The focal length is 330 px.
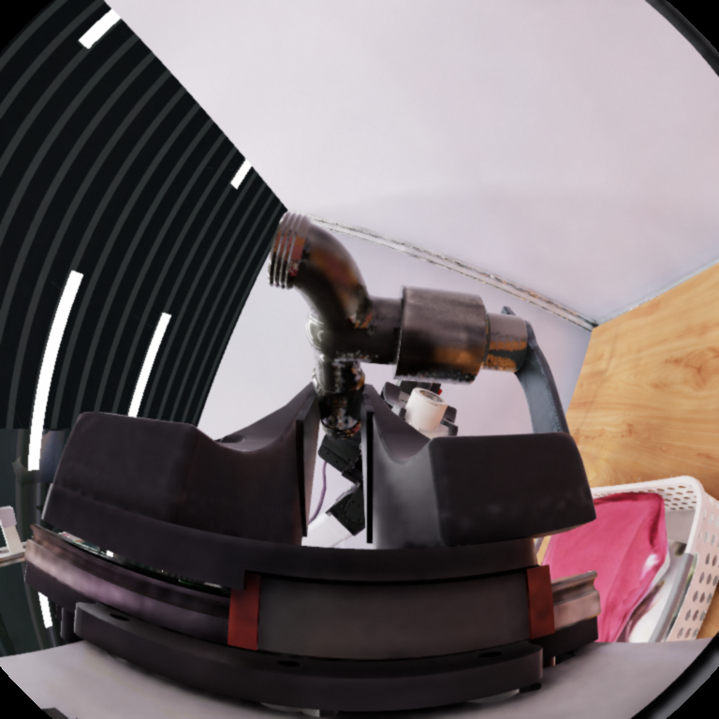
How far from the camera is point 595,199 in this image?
13.37 inches

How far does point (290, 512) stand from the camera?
0.294ft

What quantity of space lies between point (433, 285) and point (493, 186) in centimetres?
38.8

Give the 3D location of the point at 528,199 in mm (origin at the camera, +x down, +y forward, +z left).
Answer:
(-256, 431, -271)

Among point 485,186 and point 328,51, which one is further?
point 485,186

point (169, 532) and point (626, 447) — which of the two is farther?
point (626, 447)

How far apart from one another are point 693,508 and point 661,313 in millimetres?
341

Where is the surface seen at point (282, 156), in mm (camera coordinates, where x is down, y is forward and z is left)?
(-448, 611, 171)

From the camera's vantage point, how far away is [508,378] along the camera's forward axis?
0.759 meters

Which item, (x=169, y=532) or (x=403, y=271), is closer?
(x=169, y=532)

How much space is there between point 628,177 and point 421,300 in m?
0.423

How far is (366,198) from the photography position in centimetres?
68.0

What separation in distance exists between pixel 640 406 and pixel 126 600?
0.580 m

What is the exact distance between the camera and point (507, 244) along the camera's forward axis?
0.599m

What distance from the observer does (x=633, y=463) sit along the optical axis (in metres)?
0.335

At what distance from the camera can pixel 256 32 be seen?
0.860ft

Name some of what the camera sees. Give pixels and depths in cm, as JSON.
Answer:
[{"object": "white plastic basket", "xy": [680, 523], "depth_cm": 19.3}, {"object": "dark grey water faucet", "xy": [441, 355], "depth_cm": 8.6}]

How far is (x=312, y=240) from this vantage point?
0.071 meters
